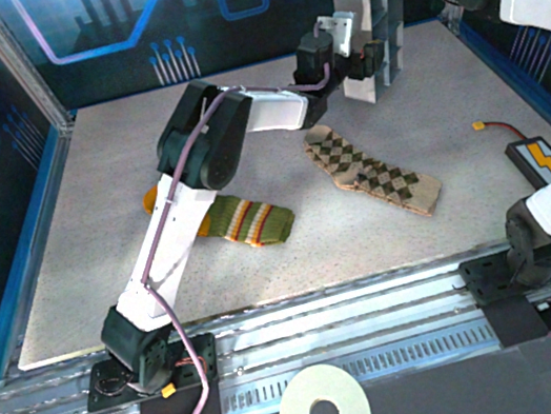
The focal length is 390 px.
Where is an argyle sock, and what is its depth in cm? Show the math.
Position in the image: (387, 184)
Edge pixels: (306, 142), (433, 203)
Size in pixels = sqrt((433 - 306)^2 + (203 - 142)^2) = 141 px
Real size: about 29.1 cm
Distance = focal length * real size / size in pixels = 390 * 29.1 / 141 = 80.5 cm
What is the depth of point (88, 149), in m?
1.007
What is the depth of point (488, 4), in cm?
48.2
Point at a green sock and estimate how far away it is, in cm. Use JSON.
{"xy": [258, 230], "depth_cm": 75.1}
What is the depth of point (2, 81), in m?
0.940
